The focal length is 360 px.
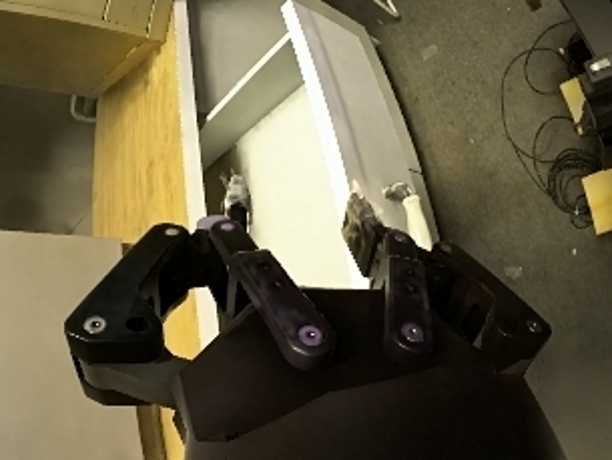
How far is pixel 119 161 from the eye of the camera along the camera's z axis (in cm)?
74.0

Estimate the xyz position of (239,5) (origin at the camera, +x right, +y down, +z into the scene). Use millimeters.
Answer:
(-134, -530, 733)

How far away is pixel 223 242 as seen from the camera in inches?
4.41

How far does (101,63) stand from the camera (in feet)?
2.220

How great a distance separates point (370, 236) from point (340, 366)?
0.075m

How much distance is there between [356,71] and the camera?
1.318ft

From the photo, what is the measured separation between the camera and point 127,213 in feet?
2.183

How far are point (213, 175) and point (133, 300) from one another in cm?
62.8

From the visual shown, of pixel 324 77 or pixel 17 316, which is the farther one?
pixel 17 316

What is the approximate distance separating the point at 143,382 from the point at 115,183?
31.77 inches

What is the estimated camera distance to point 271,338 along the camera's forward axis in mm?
83

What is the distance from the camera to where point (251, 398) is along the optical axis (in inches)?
2.63

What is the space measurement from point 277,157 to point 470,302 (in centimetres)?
45.5

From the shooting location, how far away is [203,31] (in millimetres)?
620

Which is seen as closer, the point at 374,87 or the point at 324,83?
the point at 324,83

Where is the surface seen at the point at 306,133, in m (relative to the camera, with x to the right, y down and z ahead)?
(0.002, -0.134, 0.499)

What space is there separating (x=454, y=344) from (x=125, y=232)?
2.320 feet

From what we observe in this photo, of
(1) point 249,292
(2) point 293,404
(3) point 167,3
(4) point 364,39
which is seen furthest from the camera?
(4) point 364,39

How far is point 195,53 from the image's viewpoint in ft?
1.924

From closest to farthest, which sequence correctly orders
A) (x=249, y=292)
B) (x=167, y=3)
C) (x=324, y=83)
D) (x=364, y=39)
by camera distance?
(x=249, y=292) < (x=324, y=83) < (x=167, y=3) < (x=364, y=39)

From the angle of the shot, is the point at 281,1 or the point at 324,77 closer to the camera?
the point at 324,77

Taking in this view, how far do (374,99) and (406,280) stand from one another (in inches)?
13.74

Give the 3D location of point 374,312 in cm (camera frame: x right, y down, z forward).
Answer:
(1.9, 2.2, 9.8)
